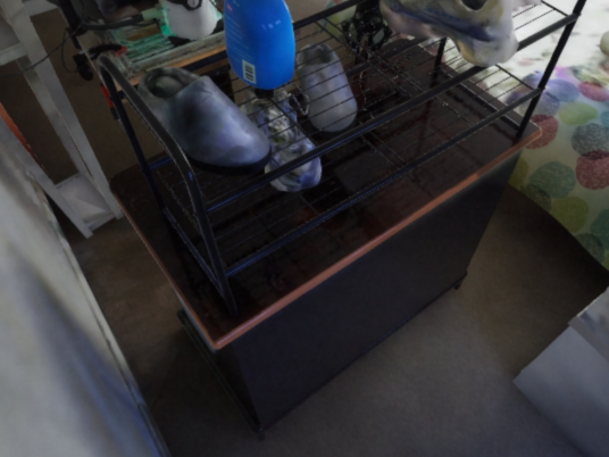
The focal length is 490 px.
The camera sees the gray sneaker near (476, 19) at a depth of 77.5 cm.
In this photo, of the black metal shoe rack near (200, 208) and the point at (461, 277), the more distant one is the point at (461, 277).
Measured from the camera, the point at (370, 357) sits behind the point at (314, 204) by 61.0 cm.
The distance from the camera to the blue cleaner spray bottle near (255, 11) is 70.5 cm.
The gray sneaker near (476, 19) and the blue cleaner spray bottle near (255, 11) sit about 35.0 cm from each other.
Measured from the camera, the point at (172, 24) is 143.4 cm away.
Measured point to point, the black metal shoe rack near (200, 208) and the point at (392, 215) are 51.0 cm apart.
